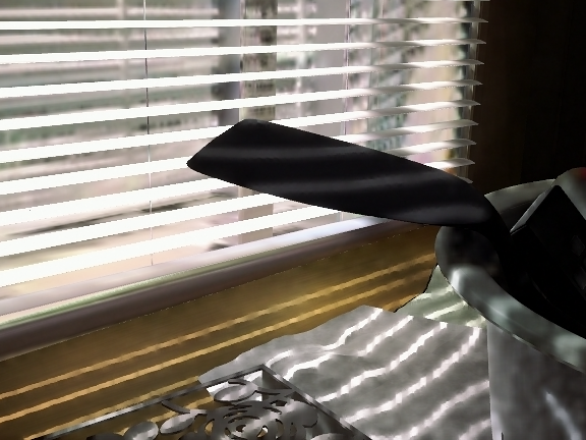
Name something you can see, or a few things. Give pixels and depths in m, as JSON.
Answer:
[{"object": "black paddle", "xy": [320, 158], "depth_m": 0.361}, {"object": "openwork floral panel", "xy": [281, 420], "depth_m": 0.435}]

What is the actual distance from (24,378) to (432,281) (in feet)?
1.070

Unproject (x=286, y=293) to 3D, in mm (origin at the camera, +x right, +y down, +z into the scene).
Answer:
(-5, 59, 697)

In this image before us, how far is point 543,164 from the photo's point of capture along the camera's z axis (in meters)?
1.102

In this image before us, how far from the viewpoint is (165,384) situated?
1.800ft

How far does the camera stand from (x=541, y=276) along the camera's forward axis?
0.362 metres

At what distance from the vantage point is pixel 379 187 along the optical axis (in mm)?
337

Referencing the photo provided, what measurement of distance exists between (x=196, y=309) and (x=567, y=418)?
42.0 cm

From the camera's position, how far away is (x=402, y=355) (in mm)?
579

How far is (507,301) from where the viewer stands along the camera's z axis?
10.88 inches

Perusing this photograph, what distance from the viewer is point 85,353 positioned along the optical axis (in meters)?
0.588

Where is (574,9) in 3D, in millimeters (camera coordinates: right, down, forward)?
(350, -261, 1067)

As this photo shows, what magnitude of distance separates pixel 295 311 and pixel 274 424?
23.5 cm

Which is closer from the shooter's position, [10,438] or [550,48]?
[10,438]

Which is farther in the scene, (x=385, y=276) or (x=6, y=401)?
(x=385, y=276)

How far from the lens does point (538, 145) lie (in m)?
1.081

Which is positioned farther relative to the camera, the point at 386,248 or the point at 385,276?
the point at 386,248

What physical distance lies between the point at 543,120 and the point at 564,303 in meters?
0.759
